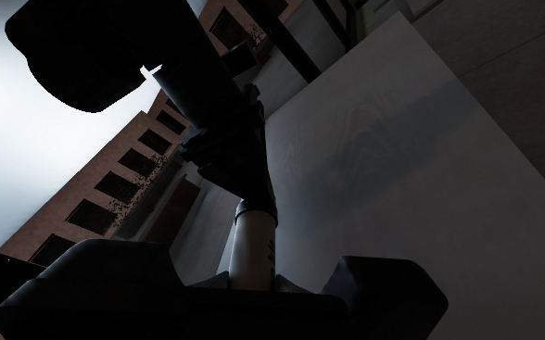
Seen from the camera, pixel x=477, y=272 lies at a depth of 14 centimetres.
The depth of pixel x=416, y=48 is 33 centimetres.
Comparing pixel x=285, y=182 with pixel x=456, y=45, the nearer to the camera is pixel x=285, y=182.
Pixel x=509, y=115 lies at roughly 88 centimetres from the camera.
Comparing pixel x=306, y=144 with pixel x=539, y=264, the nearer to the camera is pixel x=539, y=264.
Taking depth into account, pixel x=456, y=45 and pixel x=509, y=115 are 71 centimetres apart.
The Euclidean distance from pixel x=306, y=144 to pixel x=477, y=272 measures 30 centimetres.
